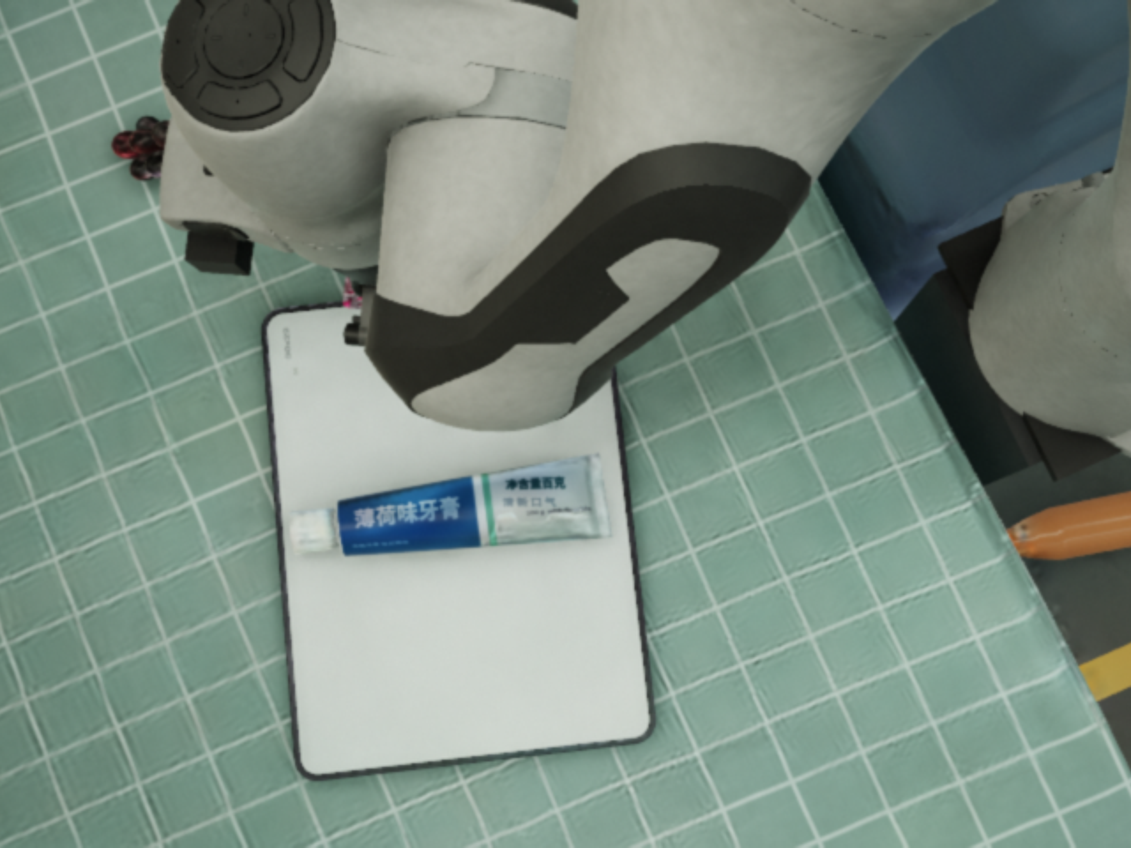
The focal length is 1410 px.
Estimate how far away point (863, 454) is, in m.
0.903
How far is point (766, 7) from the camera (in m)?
0.346
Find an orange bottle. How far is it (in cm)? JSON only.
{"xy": [1068, 539], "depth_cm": 156.5}
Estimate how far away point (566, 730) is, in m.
0.872
